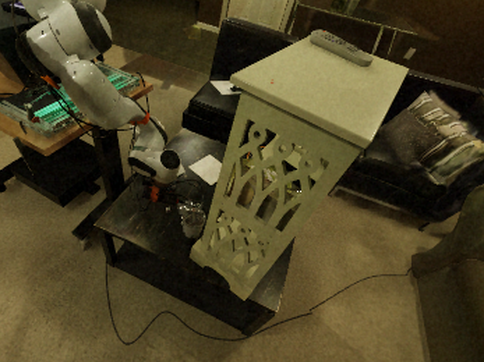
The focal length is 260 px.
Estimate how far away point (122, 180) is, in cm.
141.8
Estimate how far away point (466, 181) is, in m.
1.48
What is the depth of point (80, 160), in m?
1.59
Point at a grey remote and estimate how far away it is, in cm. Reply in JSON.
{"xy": [325, 41], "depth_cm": 61.4}
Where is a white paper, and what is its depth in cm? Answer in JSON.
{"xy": [209, 169], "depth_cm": 135.8}
